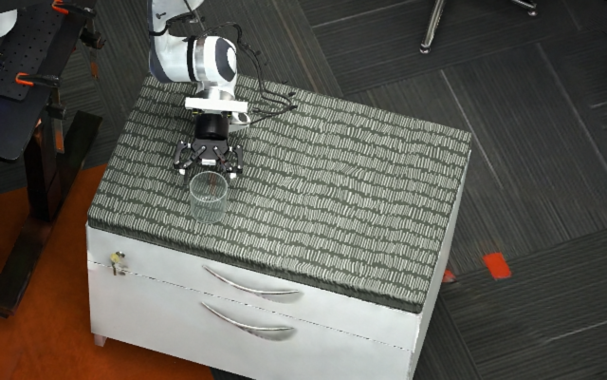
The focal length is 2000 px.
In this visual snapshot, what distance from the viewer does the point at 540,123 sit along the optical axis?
17.229 ft

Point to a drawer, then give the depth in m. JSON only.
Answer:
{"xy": [296, 347], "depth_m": 4.519}

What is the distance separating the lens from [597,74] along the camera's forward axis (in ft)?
17.56

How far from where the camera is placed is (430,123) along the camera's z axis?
4512 millimetres

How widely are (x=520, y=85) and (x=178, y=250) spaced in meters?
1.36

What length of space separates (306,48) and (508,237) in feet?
2.54

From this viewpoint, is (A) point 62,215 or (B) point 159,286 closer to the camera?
(B) point 159,286

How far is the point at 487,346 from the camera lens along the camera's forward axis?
15.949 feet

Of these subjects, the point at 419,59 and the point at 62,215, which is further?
the point at 419,59

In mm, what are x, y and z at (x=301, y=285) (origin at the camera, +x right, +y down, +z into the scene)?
(-5, 206, 4318)

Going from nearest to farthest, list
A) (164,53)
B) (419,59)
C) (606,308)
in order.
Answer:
(164,53)
(606,308)
(419,59)

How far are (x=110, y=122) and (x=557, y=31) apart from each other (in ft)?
4.07

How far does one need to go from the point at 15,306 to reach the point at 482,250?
116.8 cm

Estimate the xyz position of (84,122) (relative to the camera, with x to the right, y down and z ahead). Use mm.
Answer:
(-556, -172, 5086)

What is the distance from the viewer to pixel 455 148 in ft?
14.69

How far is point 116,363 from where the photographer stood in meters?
4.78

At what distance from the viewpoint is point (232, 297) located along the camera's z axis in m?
4.43

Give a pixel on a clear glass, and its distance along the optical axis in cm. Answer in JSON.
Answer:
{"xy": [202, 198], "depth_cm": 435.9}

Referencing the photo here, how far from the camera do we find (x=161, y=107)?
14.764 ft
